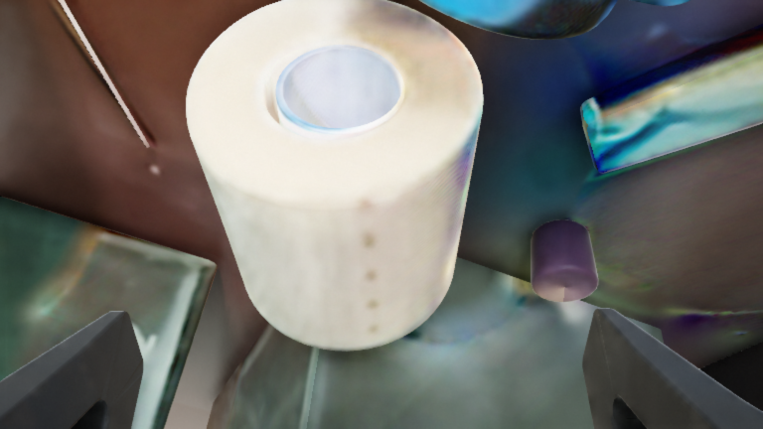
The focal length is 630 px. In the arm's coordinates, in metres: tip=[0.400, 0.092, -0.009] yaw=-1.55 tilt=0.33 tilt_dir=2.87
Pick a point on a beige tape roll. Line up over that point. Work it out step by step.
Beige tape roll: at (336, 222)
Where the gripper would land: (372, 252)
Error right in the picture ≈ -0.007 m
Error up in the picture ≈ 0.011 m
Picture right, in the arm's axes = (cos(yaw), sin(yaw)) = (cos(-1.55), sin(-1.55)) = (0.021, -1.000)
Picture up, in the arm's axes = (-sin(yaw), cos(yaw)) = (1.000, 0.021)
Move = error right × picture right + error up × picture up = -0.007 × (0.021, -1.000) + 0.011 × (1.000, 0.021) = (0.011, 0.007) m
Target = tip + move = (0.400, 0.092) + (0.011, 0.007) = (0.411, 0.099) m
Length of the move = √(0.011² + 0.007²) = 0.013 m
Lined up to begin with (within 0.02 m)? 0.013 < 0.02, so yes
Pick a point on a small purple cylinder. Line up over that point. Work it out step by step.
Small purple cylinder: at (558, 240)
Where the gripper would land: (372, 252)
Error right in the picture ≈ 0.050 m
Error up in the picture ≈ -0.055 m
Picture right, in the arm's axes = (cos(yaw), sin(yaw)) = (cos(-1.55), sin(-1.55)) = (0.021, -1.000)
Picture up, in the arm's axes = (-sin(yaw), cos(yaw)) = (1.000, 0.021)
Move = error right × picture right + error up × picture up = 0.050 × (0.021, -1.000) + (-0.055) × (1.000, 0.021) = (-0.054, -0.051) m
Target = tip + move = (0.400, 0.092) + (-0.054, -0.051) = (0.346, 0.041) m
Length of the move = √((-0.054)² + (-0.051)²) = 0.074 m
Lined up to begin with (within 0.02 m)? 0.074 ≥ 0.02, so no
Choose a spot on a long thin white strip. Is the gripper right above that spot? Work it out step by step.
Long thin white strip: at (62, 3)
Where the gripper would land: (372, 252)
Error right in the picture ≈ -0.078 m
Error up in the picture ≈ 0.016 m
Picture right, in the arm's axes = (cos(yaw), sin(yaw)) = (cos(-1.55), sin(-1.55)) = (0.021, -1.000)
Picture up, in the arm's axes = (-sin(yaw), cos(yaw)) = (1.000, 0.021)
Move = error right × picture right + error up × picture up = -0.078 × (0.021, -1.000) + 0.016 × (1.000, 0.021) = (0.014, 0.078) m
Target = tip + move = (0.400, 0.092) + (0.014, 0.078) = (0.414, 0.170) m
Length of the move = √(0.014² + 0.078²) = 0.079 m
Lined up (within 0.02 m)? 0.079 ≥ 0.02, so no
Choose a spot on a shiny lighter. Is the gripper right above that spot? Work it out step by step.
Shiny lighter: at (709, 92)
Where the gripper would land: (372, 252)
Error right in the picture ≈ 0.070 m
Error up in the picture ≈ 0.007 m
Picture right, in the arm's axes = (cos(yaw), sin(yaw)) = (cos(-1.55), sin(-1.55)) = (0.021, -1.000)
Picture up, in the arm's axes = (-sin(yaw), cos(yaw)) = (1.000, 0.021)
Move = error right × picture right + error up × picture up = 0.070 × (0.021, -1.000) + 0.007 × (1.000, 0.021) = (0.008, -0.070) m
Target = tip + move = (0.400, 0.092) + (0.008, -0.070) = (0.408, 0.022) m
Length of the move = √(0.008² + (-0.070)²) = 0.070 m
Lined up (within 0.02 m)? 0.070 ≥ 0.02, so no
